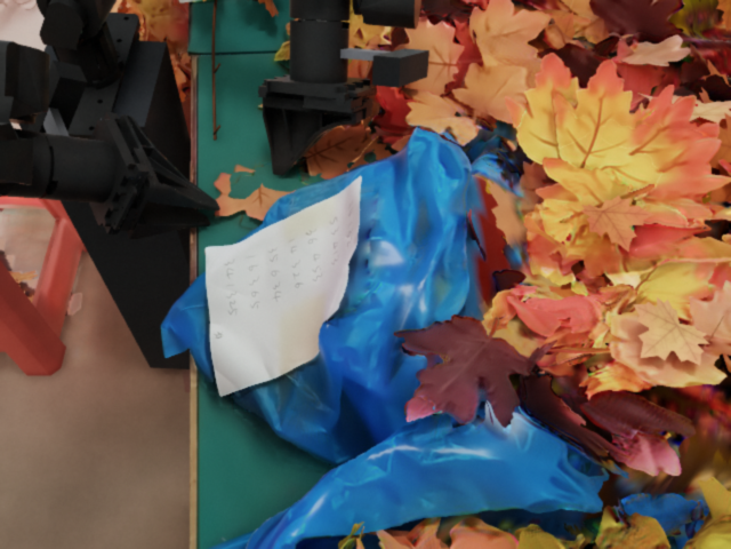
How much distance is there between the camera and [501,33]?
731mm

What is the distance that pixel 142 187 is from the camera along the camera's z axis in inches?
23.62

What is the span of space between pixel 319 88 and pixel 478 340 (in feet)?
0.945

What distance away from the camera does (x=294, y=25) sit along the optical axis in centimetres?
62.6

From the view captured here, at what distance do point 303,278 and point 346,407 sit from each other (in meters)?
0.115

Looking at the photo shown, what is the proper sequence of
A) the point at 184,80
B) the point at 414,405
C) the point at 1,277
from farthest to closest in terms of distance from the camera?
the point at 184,80 > the point at 1,277 > the point at 414,405

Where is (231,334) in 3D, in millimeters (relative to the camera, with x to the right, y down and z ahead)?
(-115, 51, 577)

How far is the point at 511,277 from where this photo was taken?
0.539 m

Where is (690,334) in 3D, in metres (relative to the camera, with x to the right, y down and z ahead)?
(0.236, 0.044, 0.489)

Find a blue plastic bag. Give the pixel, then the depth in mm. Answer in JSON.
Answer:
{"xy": [380, 493], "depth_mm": 463}

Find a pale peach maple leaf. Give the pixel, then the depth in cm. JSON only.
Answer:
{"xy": [660, 341], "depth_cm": 48.7}

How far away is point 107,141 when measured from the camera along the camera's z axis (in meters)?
0.612

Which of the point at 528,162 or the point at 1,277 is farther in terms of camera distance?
the point at 1,277

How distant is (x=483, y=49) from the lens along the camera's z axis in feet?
2.293

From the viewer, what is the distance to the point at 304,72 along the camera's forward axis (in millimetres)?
634

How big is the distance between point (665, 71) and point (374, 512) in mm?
591

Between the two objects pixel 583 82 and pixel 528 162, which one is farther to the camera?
pixel 583 82

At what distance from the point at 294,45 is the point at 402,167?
0.162 metres

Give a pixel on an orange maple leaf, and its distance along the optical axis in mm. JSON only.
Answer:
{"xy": [620, 231], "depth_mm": 556}

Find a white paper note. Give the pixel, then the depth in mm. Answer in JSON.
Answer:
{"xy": [267, 320], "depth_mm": 566}

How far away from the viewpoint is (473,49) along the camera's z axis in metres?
0.737
